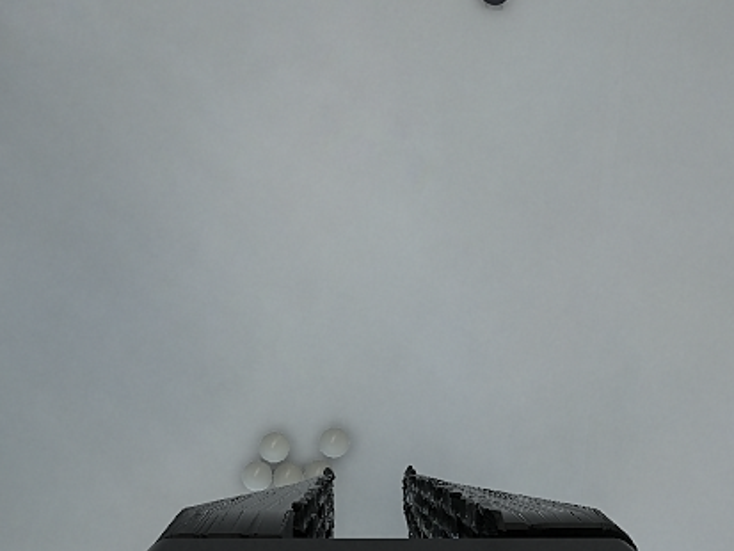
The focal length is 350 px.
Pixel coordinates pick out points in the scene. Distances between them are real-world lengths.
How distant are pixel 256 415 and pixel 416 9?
24.8 centimetres

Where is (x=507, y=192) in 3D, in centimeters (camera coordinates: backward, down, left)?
(-21.2, -4.5, -8.1)

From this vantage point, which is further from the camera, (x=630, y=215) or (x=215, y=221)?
(x=630, y=215)

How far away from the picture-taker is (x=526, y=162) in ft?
0.703

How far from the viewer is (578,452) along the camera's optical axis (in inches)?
8.27

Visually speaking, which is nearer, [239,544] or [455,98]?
[239,544]

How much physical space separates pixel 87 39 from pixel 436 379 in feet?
0.891

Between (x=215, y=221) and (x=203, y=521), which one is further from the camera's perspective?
(x=215, y=221)

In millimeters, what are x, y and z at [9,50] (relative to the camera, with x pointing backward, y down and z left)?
(-191, -121, 196)

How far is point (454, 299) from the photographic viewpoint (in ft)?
0.679

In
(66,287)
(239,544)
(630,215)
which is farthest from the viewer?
(630,215)

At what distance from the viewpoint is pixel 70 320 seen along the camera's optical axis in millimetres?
187

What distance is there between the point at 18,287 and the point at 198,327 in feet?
0.328

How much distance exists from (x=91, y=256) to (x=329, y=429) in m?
0.164

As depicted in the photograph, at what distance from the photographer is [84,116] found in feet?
0.632

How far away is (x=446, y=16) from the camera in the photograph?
213mm

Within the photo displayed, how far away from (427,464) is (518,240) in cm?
14.1

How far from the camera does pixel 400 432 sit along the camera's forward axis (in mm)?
201

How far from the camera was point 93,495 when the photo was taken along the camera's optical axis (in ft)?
0.604

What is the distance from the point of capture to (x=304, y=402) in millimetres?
197

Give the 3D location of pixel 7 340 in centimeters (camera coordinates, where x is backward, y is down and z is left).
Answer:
(-18.4, 3.8, 19.9)

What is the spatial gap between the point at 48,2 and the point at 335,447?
290 mm

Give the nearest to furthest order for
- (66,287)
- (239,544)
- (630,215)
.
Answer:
(239,544) → (66,287) → (630,215)
